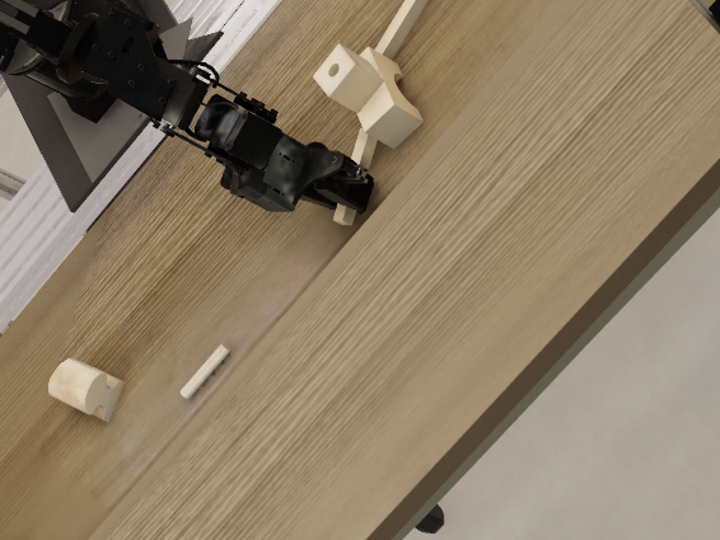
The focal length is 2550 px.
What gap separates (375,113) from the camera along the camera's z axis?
174.2 centimetres

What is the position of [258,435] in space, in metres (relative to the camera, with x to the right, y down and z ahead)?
(-0.061, 0.100, 1.546)

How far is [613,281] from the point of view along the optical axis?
1.40 m

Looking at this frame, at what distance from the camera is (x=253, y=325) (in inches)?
70.85

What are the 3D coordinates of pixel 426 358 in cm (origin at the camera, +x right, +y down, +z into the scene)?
(3.8, 5.1, 146.9)

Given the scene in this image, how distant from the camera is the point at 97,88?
1997 mm

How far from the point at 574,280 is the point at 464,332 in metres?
0.08

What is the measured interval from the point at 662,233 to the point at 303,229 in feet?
1.51

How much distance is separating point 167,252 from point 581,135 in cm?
53.0

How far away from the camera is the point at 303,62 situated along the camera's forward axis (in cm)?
186.9

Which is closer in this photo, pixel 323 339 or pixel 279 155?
pixel 323 339

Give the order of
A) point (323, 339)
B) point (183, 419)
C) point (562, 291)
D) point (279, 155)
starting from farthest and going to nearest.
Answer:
point (183, 419), point (279, 155), point (323, 339), point (562, 291)

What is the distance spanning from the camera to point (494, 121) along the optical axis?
1.50 metres

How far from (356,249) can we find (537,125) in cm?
14.4

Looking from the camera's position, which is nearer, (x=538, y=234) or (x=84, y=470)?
(x=538, y=234)

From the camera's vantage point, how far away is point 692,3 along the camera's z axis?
4.678 ft

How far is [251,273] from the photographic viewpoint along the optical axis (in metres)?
1.82
